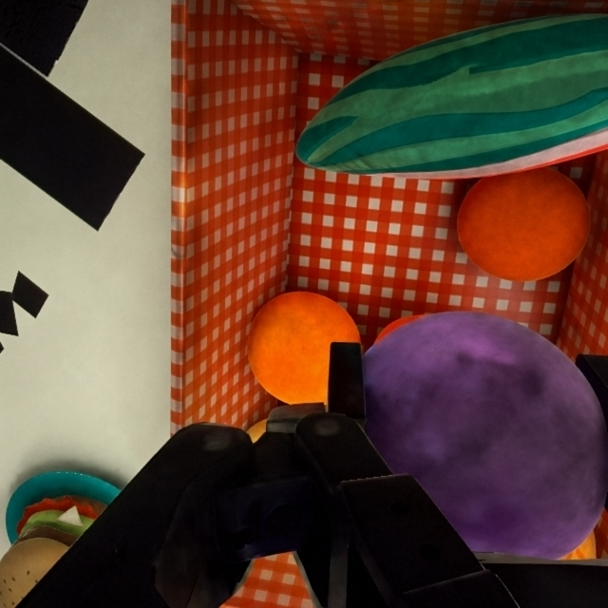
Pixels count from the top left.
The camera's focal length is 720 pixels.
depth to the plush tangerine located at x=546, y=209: 28.5cm
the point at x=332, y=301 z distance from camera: 33.1cm
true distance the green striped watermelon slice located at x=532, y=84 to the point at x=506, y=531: 13.2cm
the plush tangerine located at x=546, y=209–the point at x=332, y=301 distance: 10.1cm
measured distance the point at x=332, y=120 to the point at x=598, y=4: 8.9cm
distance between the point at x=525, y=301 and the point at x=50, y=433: 28.0cm
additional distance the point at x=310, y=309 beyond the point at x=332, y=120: 7.8cm
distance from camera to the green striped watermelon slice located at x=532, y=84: 20.9cm
